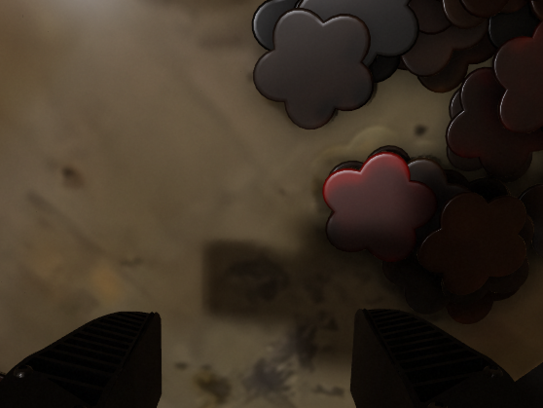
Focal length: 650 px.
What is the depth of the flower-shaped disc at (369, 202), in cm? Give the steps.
Real span: about 4.1 cm
Endpoints: (322, 191), (433, 217)
Span in pixels = sqrt((433 - 322)^2 + (217 - 191)^2) = 114 px
Depth = focal length * real span / span in pixels = 650 * 4.1 / 114 = 23.4 cm
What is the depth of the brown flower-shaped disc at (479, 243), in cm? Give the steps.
Real span: about 4.0 cm
Endpoints: (419, 243), (525, 243)
Span in pixels = 525 - 419 = 106 px
Depth = focal length * real span / span in pixels = 650 * 4.0 / 106 = 24.5 cm
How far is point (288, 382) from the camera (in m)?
0.273
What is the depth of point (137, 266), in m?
0.255
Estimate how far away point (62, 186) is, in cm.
24.4
